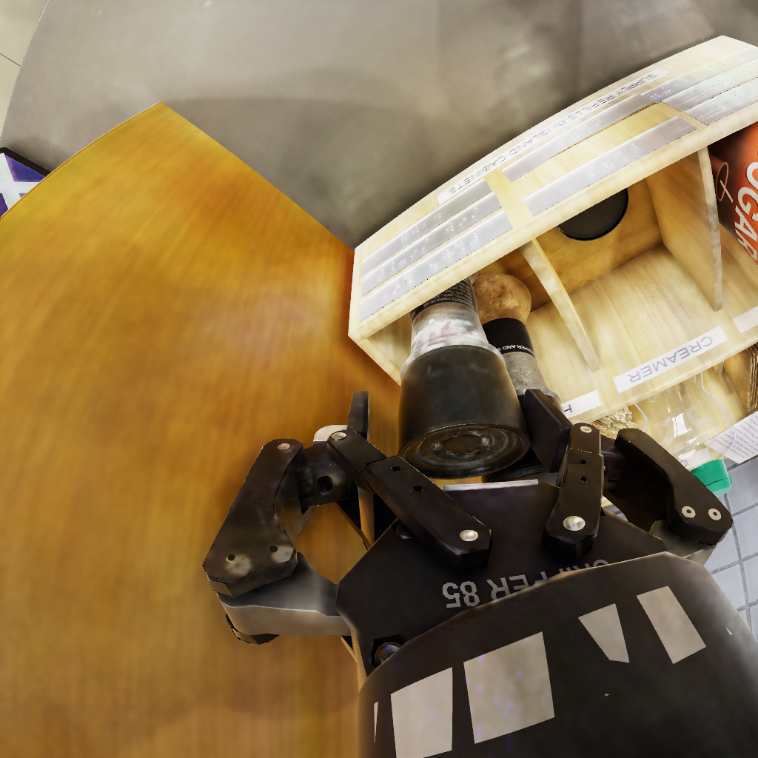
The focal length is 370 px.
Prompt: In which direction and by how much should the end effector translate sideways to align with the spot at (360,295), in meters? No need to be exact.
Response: Left: 0.04 meters

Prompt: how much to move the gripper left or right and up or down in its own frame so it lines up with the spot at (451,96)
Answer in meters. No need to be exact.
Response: Right: 0.01 meters / up: 0.16 meters

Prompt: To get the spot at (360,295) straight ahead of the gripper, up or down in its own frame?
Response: Up

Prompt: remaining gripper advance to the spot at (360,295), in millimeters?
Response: 50 millimeters

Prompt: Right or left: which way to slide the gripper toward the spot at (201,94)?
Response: Left

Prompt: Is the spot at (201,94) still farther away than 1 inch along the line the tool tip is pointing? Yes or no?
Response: Yes

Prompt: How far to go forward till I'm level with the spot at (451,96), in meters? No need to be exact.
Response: 0.05 meters

